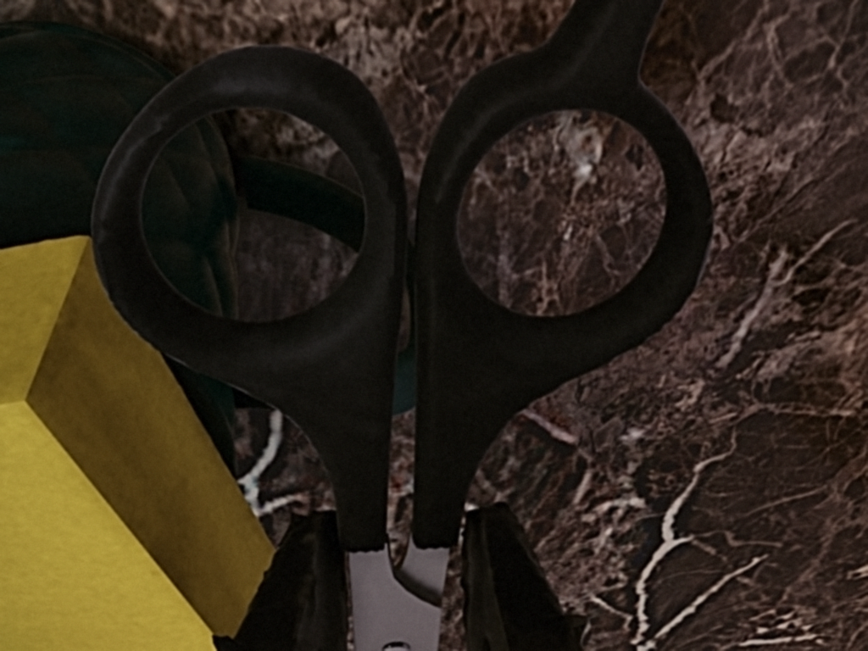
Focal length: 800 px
gripper pushed 300 millimeters where it points... still short of the surface at (800,588)? Answer yes or no. Answer: no
Looking at this photo, what's the depth of the surface at (417,179)? Answer: 196 millimeters
What's the straight-line gap from fingertip to the surface at (760,347)? Answer: 181 millimeters
From the jaws, how far left or right is the surface at (417,179)? Answer: 5 millimeters to the right
The gripper needs to line up with the surface at (800,588); what side-to-side move does that take? Answer: 179 millimeters to the right
